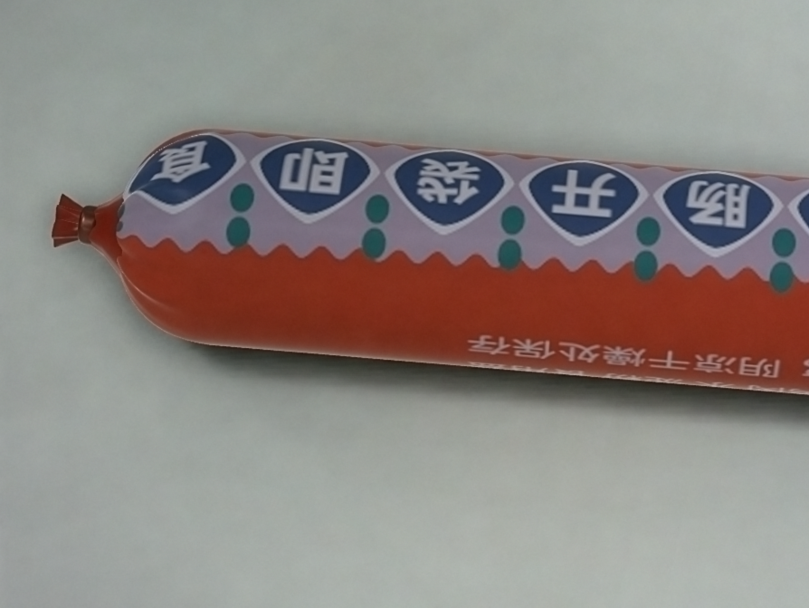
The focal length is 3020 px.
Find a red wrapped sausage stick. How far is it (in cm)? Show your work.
Location: (599, 246)
Edge pixels: (600, 376), (618, 161)
Apparent size = sqrt((618 - 600)**2 + (376 - 161)**2) = 216 px
Real size ~ 2.7 cm
Distance = focal length * real size / apparent size = 3020 * 2.7 / 216 = 37.8 cm
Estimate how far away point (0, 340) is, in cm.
39.8
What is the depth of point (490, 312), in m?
0.38
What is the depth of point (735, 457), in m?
0.39
